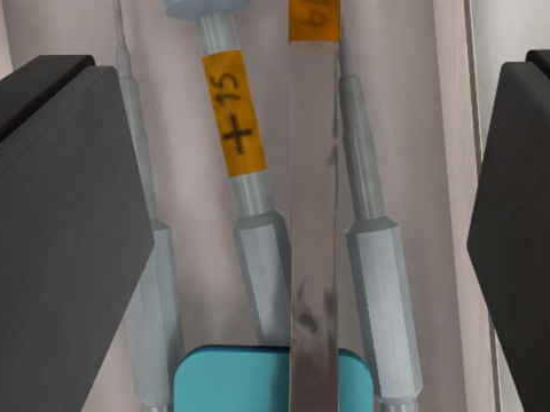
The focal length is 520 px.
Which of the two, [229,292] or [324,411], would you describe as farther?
[229,292]

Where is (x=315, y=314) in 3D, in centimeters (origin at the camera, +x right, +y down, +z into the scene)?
(0.8, 2.0, 9.7)

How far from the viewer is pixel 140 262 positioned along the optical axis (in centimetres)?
7.0

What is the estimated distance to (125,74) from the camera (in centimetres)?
10.9

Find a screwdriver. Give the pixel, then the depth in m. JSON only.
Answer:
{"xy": [390, 342], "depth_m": 0.103}

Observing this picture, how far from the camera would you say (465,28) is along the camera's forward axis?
3.46 inches

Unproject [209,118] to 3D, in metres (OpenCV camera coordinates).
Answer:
(-0.014, -0.019, 0.115)

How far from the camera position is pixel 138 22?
0.114m

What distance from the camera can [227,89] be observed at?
101 mm

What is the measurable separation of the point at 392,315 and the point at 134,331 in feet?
0.173

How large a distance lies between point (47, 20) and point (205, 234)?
5.8 centimetres

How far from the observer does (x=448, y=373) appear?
4.56 inches

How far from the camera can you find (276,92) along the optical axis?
11.3cm

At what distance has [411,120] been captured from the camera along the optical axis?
111 millimetres

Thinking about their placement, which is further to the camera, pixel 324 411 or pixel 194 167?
pixel 194 167

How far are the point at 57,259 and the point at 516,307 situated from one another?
0.045 metres

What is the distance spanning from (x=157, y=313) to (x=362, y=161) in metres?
0.052
